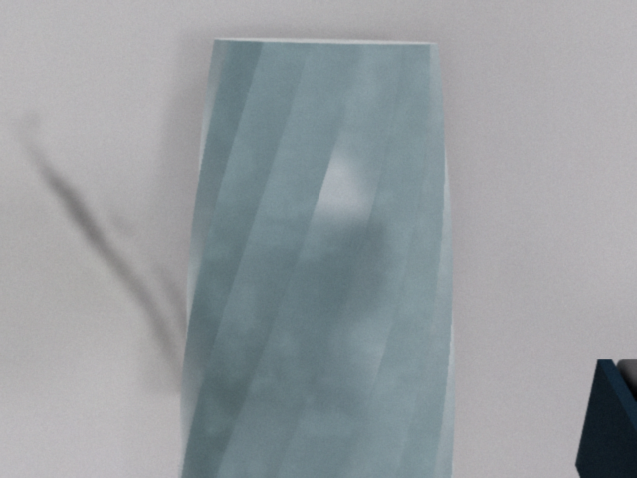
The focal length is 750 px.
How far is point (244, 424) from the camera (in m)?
0.189
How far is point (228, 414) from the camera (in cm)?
19.2
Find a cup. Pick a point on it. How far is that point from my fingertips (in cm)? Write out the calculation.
Where the fingertips would meet: pixel (265, 413), depth ≈ 11.1 cm
Cup: pixel (293, 192), depth ≈ 17.5 cm
Forward = object depth − fingertip depth = 17.5 − 11.1 = 6.4 cm
Right of the fingertips ≈ 0.2 cm
Down from the fingertips ≈ -3.7 cm
Distance = √(forward² + right² + down²) = √(6.4² + 0.2² + (-3.7)²) = 7.4 cm
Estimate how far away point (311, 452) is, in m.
0.186
